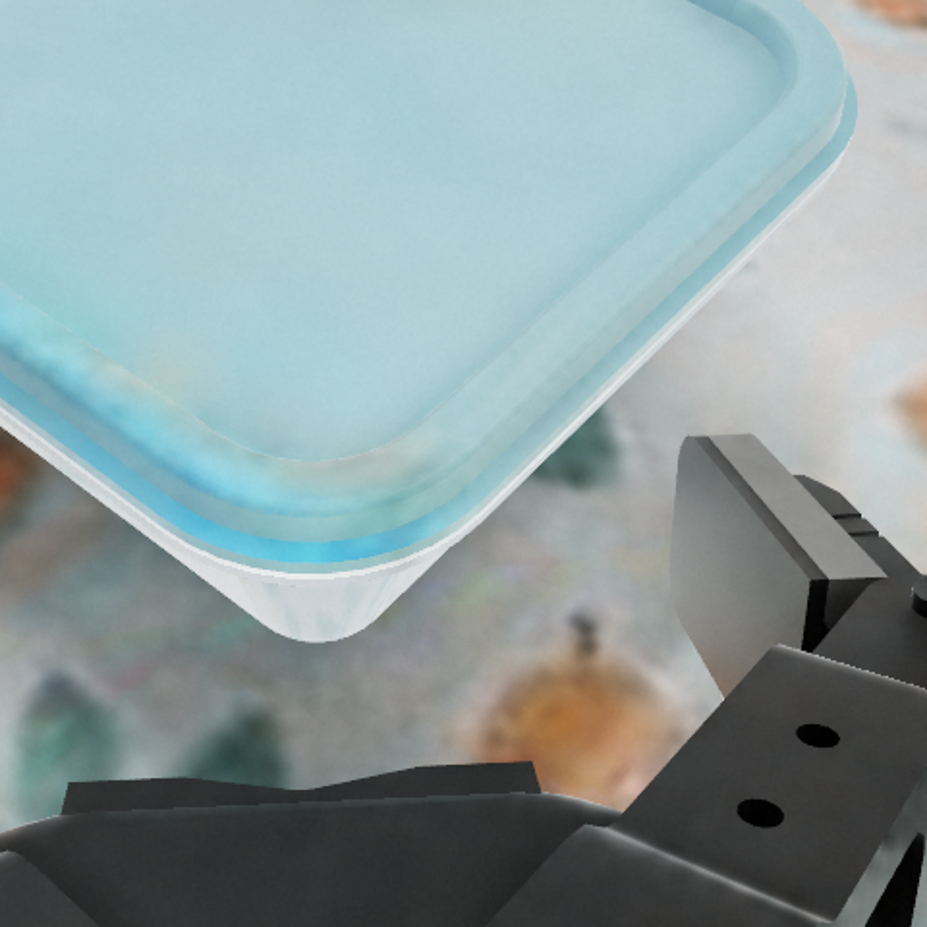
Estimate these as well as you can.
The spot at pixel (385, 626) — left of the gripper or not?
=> No
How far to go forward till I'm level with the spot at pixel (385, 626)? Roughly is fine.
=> Approximately 0.01 metres.
